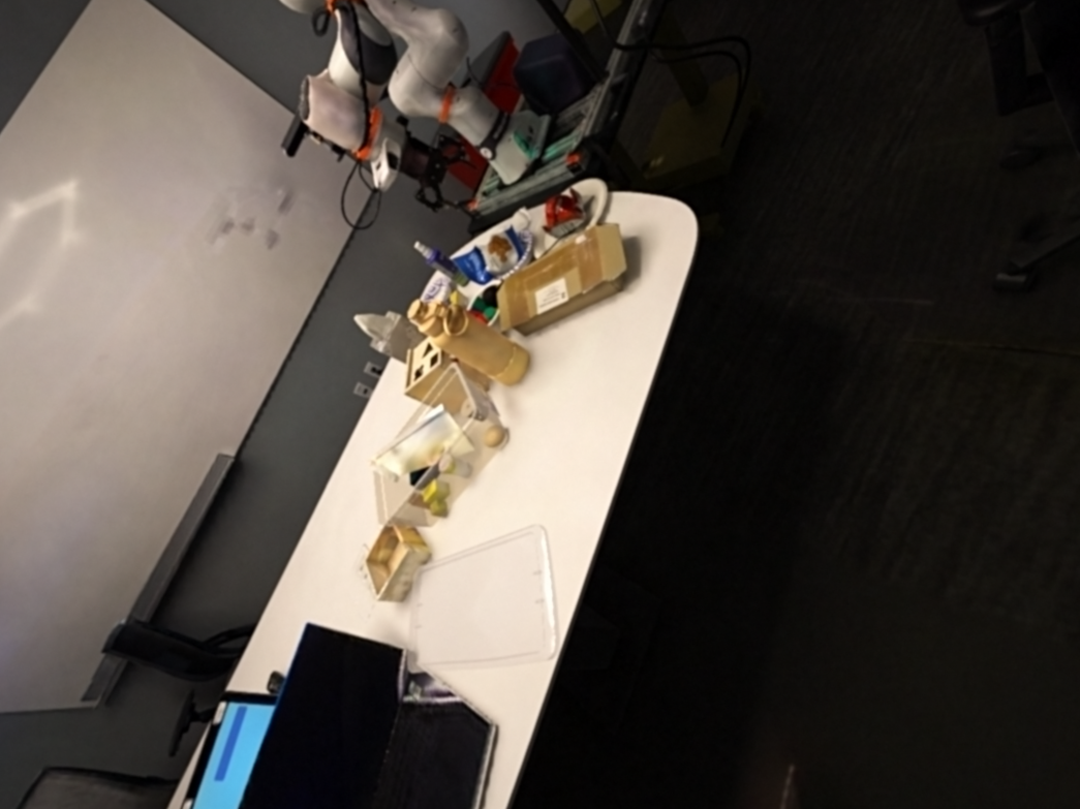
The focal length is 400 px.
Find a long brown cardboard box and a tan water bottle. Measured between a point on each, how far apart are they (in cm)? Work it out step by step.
Long brown cardboard box: at (572, 265), depth ≈ 78.5 cm
Tan water bottle: at (476, 344), depth ≈ 78.6 cm
Gap across the image ≈ 24.1 cm
Depth gap = 78.6 - 78.5 = 0.1 cm
Distance = sqrt(gap across the image^2 + depth gap^2) = sqrt(24.1^2 + 0.1^2) = 24.1 cm
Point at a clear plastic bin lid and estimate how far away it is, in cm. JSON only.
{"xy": [462, 593], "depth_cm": 72.4}
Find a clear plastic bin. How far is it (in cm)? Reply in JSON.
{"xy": [462, 464], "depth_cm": 79.2}
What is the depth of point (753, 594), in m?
1.074
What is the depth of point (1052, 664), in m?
0.724
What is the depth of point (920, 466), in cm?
94.6
